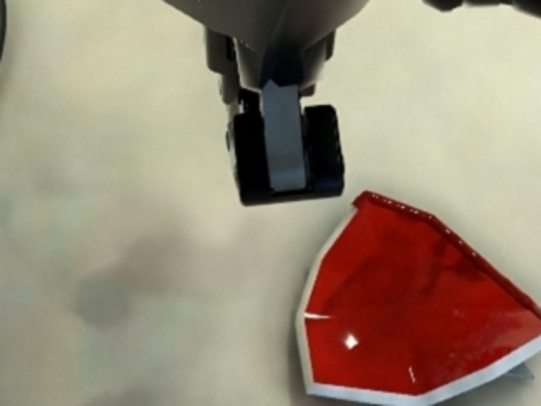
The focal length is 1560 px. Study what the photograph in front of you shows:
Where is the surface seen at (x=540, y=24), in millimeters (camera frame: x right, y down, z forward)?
(101, -67, 589)

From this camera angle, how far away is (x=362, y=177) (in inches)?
21.99

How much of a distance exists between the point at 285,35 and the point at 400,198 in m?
0.20

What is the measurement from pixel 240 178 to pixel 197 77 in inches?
7.58

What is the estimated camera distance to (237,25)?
0.36 metres

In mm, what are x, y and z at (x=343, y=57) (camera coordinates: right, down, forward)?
(27, -54, 583)

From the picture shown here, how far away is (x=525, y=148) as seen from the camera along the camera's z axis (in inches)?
22.17

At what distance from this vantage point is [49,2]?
0.60m

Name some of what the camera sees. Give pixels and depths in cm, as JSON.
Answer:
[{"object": "large red mug shard", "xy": [446, 320], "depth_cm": 52.3}]

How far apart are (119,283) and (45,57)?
0.10 metres

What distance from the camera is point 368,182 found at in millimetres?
558

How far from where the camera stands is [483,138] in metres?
0.56

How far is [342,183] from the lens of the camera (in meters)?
0.40

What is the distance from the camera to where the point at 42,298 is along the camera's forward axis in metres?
0.54
